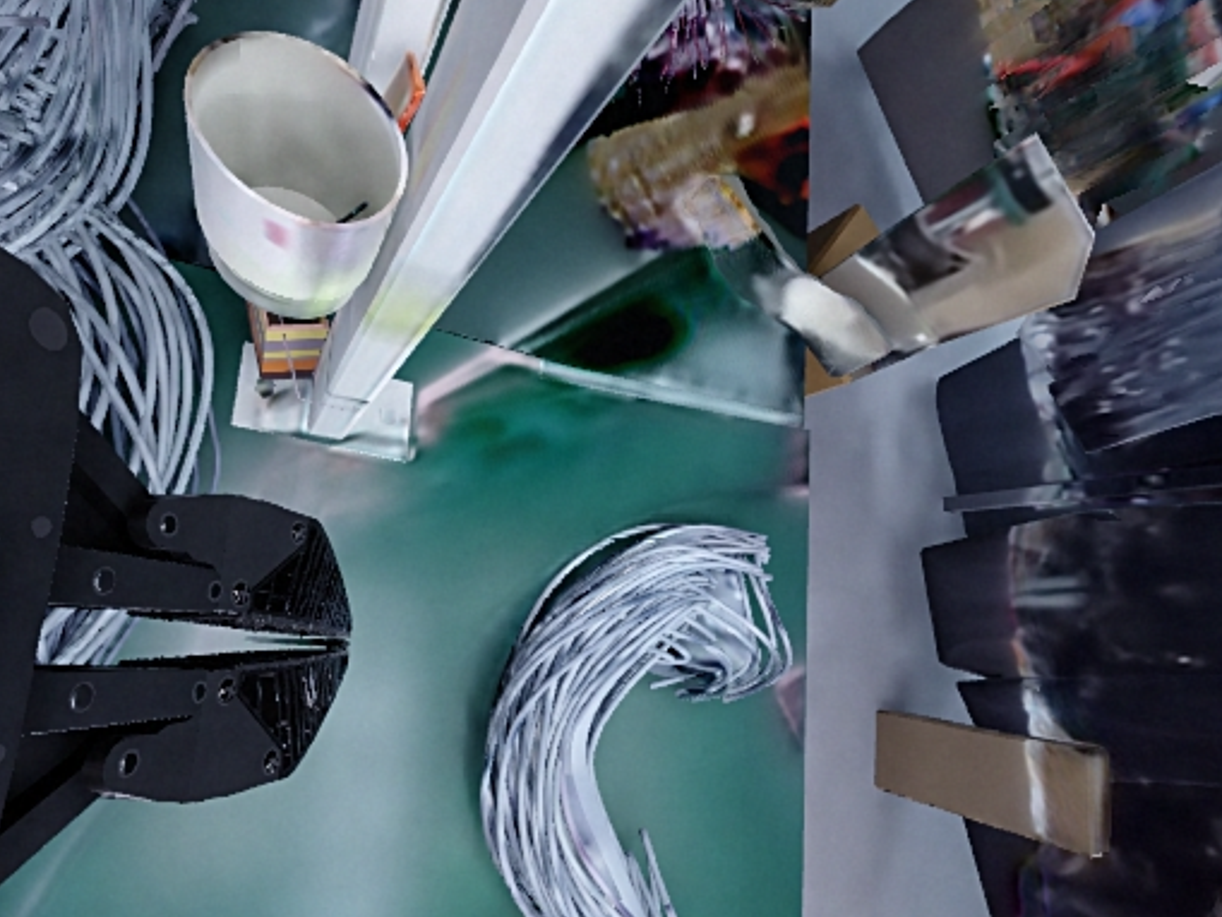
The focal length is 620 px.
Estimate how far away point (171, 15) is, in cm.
47.7
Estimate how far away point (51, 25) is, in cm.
38.3
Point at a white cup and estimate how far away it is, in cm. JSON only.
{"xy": [265, 140], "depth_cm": 27.6}
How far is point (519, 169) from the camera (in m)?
0.196
